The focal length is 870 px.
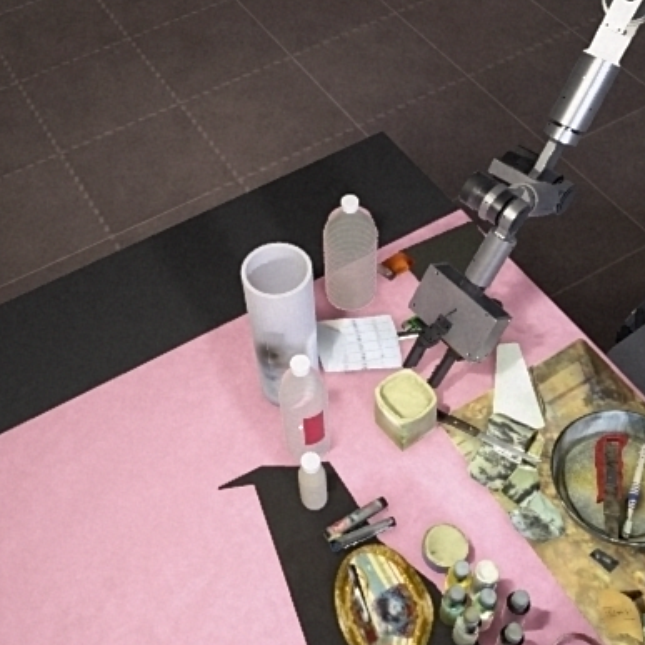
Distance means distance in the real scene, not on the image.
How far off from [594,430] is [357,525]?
401 millimetres

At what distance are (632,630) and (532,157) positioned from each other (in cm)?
77.1

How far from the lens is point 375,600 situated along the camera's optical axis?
123.8 cm

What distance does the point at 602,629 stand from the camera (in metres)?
1.211

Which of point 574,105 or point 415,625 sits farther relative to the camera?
point 574,105

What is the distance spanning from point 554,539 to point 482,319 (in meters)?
0.339

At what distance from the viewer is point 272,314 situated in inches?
48.31

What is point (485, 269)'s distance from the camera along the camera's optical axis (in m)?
1.280

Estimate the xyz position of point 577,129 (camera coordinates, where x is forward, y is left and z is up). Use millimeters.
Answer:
(1450, -416, 316)

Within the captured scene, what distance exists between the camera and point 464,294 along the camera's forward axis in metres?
1.306

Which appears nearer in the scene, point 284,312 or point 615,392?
point 284,312

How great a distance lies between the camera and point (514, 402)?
1425mm

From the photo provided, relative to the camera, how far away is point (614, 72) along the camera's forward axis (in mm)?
1417

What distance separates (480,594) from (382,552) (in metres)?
0.179

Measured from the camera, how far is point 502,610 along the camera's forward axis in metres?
1.209

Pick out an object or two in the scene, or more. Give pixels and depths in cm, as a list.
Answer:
- pale square block (404, 407): 133.7 cm
- gold rimmed tray (394, 629): 121.3 cm
- grey metal pan (575, 472): 134.8 cm

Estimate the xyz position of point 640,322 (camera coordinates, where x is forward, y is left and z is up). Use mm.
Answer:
(2206, -790, -1)

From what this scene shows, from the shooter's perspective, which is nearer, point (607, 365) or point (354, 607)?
point (354, 607)
